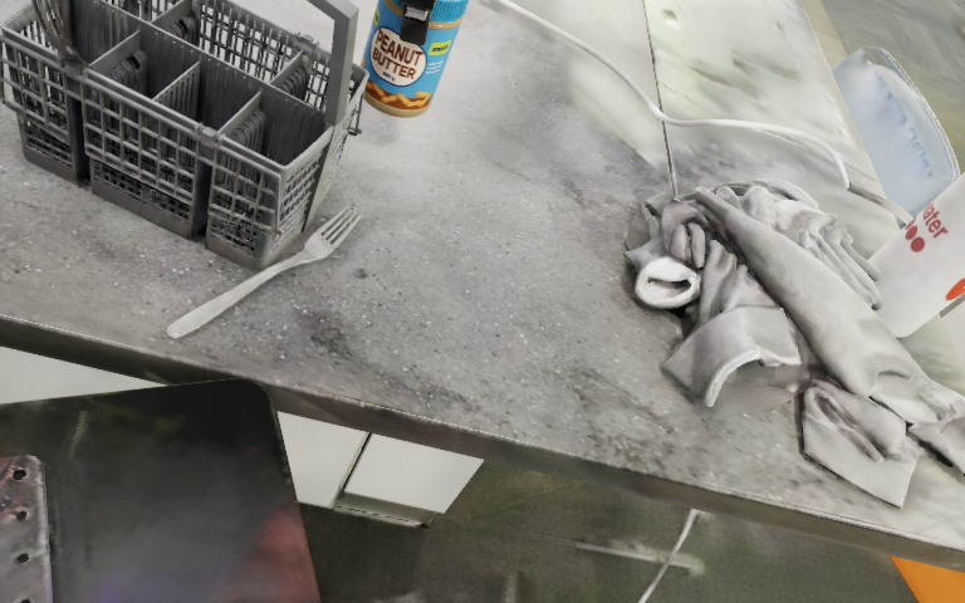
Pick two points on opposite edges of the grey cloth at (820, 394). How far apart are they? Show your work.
True size ≈ 36.8 cm
Opposite edges: (687, 194), (895, 507)
Size in the image = √((895 - 687)² + (507 - 194)²) = 376 px
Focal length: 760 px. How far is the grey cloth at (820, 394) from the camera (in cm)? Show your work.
Depth = focal length × true size / size in the image = 760 × 36.8 / 376 = 74.4 cm
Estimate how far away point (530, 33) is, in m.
1.002
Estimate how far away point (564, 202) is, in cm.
80.6
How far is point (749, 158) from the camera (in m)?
1.008
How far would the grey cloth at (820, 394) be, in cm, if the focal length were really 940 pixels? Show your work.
Depth = focal length × true size / size in the image = 940 × 36.8 / 376 = 92.0 cm
